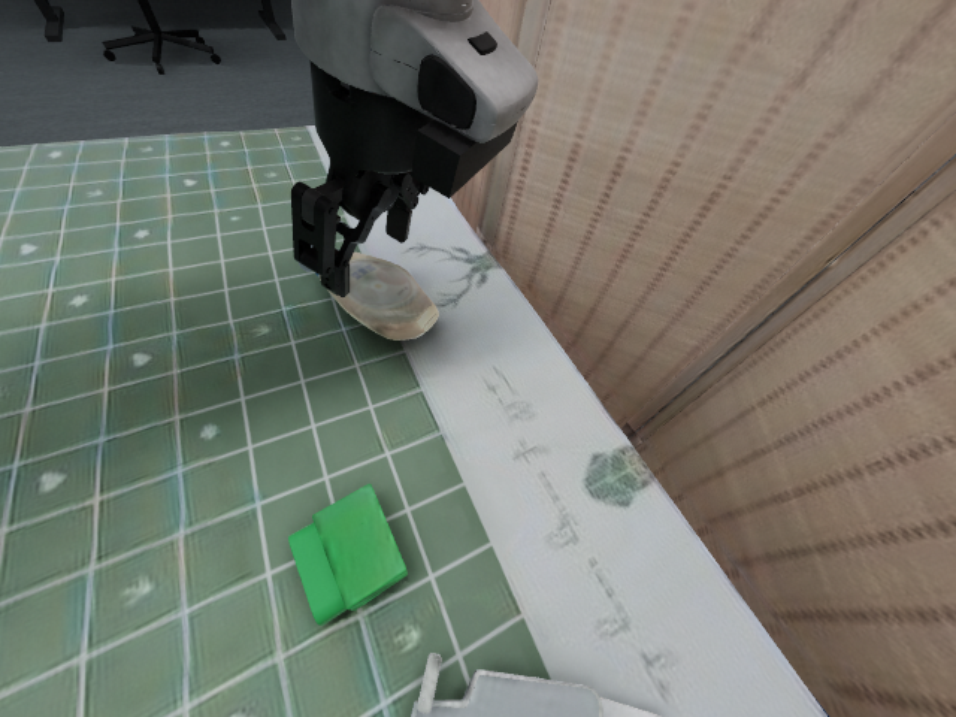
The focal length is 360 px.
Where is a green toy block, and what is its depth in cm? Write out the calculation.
Position in the image: (333, 584)
Edges: (322, 509), (367, 602)
Apparent size = √((367 - 322)² + (602 - 509)²) = 103 px
Real size ≈ 6.4 cm
Distance = focal length · real size / apparent size = 360 · 6.4 / 103 = 22.4 cm
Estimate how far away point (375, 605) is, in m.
0.241
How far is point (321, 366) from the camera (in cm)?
34.3
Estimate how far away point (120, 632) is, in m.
0.218
